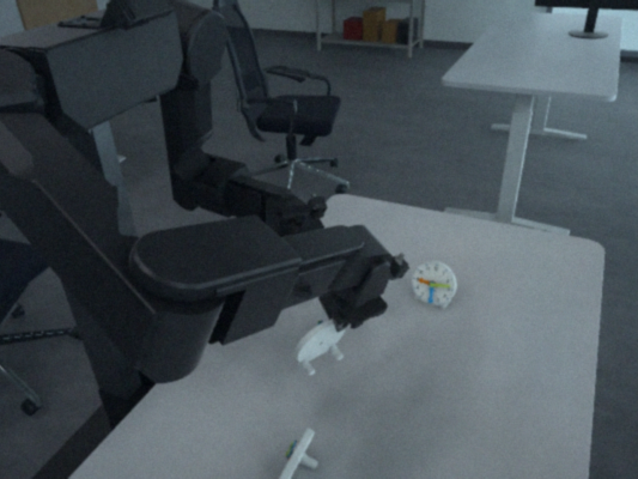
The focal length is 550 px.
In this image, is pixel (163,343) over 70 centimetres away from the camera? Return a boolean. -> false
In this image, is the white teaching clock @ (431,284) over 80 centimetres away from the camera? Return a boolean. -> true
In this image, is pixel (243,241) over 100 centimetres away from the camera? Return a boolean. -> false
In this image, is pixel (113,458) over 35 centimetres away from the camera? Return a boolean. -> true
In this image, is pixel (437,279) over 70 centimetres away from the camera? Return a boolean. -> true
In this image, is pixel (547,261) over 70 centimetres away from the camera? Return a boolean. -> true
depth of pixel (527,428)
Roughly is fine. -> about 88 centimetres
